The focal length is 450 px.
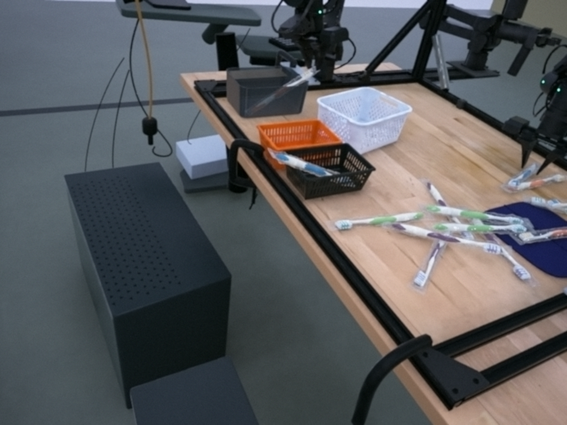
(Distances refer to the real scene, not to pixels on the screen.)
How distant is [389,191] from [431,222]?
0.366 feet

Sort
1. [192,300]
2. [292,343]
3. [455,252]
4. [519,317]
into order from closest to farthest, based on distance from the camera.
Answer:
[519,317], [455,252], [192,300], [292,343]

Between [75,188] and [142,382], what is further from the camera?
[75,188]

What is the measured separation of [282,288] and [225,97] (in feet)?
2.596

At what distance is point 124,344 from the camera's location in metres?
1.091

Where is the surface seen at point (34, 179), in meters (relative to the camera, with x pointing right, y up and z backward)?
(-1.135, 0.153, -2.053)

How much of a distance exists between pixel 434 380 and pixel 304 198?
412 millimetres

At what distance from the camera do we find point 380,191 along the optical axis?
0.922 m

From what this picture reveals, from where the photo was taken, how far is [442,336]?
636 mm

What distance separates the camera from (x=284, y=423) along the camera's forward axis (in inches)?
50.53

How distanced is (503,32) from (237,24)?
0.907 metres

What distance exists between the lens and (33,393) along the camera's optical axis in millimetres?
1261

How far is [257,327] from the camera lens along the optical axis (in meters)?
1.539

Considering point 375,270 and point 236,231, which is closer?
point 375,270

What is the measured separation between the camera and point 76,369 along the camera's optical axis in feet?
4.377

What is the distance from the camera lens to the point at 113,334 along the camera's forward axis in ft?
3.576

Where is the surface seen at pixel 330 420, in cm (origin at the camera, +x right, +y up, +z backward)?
(13.6, -60.4, -130.7)
